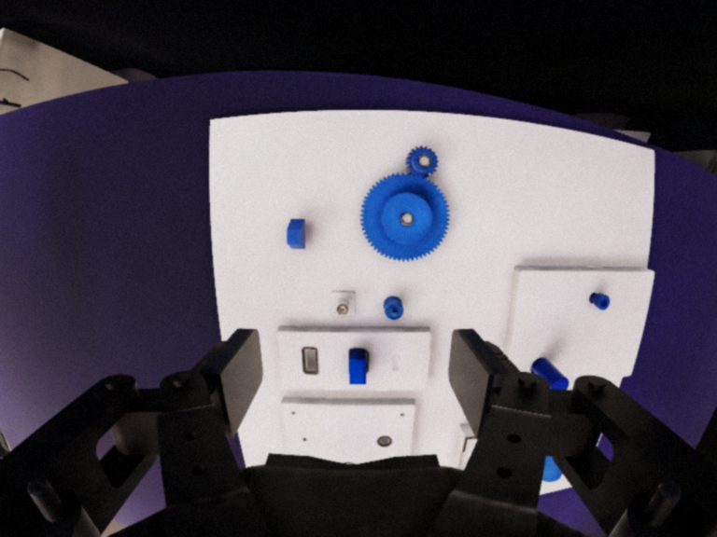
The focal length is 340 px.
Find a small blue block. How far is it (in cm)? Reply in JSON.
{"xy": [292, 241], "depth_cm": 21.9}
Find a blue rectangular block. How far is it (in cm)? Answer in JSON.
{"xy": [359, 369], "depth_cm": 23.8}
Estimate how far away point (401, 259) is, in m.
0.243
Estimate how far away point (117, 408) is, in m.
0.062
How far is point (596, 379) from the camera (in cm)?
6.9
